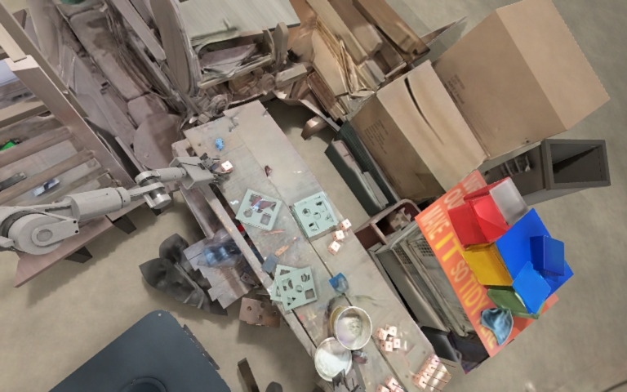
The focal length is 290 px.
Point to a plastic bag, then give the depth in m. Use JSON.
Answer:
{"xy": [229, 257], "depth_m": 1.277}

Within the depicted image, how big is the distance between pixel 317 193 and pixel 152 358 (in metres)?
0.957

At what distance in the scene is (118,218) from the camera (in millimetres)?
1323

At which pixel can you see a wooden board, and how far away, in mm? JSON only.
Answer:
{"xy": [268, 316], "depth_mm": 1248}

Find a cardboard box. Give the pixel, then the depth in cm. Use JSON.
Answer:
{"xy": [406, 124], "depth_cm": 138.4}

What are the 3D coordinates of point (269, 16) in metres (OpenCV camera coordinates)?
(-0.174, -0.699, 1.134)

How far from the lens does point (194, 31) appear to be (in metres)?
1.026

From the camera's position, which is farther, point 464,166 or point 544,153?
point 464,166

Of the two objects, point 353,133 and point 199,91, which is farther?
point 353,133

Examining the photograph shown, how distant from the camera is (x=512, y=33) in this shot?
1199 millimetres

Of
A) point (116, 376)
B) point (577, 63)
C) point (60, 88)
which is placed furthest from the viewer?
point (577, 63)

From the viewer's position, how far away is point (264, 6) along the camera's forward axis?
1.141 m

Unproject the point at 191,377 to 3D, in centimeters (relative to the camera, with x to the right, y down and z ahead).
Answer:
(-50.5, 75.2, 120.3)

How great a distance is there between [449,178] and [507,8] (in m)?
0.744

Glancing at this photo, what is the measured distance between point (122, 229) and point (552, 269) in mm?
1805

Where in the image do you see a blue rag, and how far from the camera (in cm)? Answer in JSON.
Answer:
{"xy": [501, 315], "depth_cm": 102.8}

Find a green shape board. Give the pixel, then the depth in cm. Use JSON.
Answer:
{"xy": [302, 300], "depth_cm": 100.5}

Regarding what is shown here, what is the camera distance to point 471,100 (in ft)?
4.654

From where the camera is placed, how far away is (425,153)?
1377mm

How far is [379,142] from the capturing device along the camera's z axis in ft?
5.028

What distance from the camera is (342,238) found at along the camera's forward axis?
1102mm

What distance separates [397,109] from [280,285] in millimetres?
967
